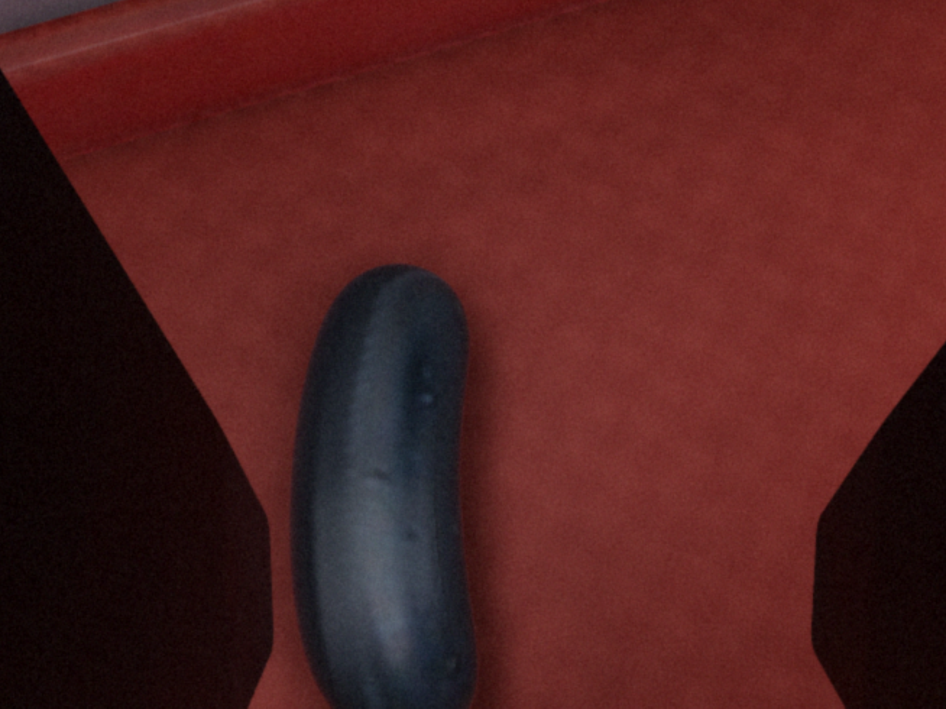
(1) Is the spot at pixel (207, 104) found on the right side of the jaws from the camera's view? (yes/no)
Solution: no
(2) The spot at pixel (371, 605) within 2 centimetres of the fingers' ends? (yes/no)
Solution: no
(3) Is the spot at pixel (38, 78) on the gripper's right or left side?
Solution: left
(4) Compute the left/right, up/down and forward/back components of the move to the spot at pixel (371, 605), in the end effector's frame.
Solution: left by 2.0 centimetres, then down by 2.4 centimetres, then forward by 4.5 centimetres
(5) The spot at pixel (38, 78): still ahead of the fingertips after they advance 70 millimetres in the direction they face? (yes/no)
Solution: yes
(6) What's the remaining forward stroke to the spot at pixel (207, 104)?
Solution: about 11.0 centimetres
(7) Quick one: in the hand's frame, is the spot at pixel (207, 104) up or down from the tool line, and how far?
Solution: up by 3.9 centimetres
